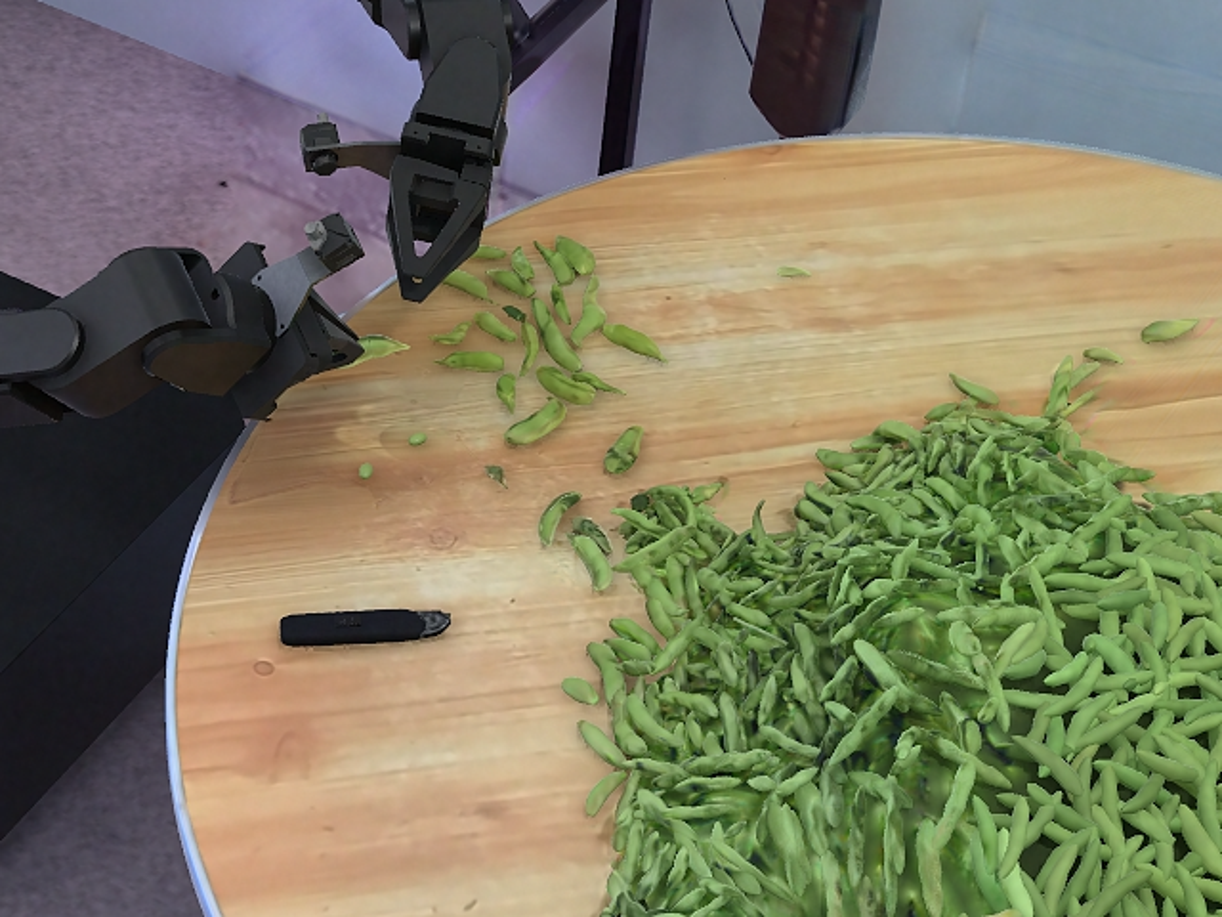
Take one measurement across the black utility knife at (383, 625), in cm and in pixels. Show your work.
Real span ≈ 10.9 cm
Edges: (280, 631), (450, 622)
Span in the image = √((450 - 280)² + (631 - 622)²) = 170 px
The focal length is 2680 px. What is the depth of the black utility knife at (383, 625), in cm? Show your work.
Distance = focal length × real span / span in the image = 2680 × 10.9 / 170 = 171.8 cm
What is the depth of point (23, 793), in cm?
248.2
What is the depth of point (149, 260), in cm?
165.5
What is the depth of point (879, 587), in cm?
164.5
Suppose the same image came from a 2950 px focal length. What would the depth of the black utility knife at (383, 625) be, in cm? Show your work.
Distance = focal length × real span / span in the image = 2950 × 10.9 / 170 = 189.1 cm
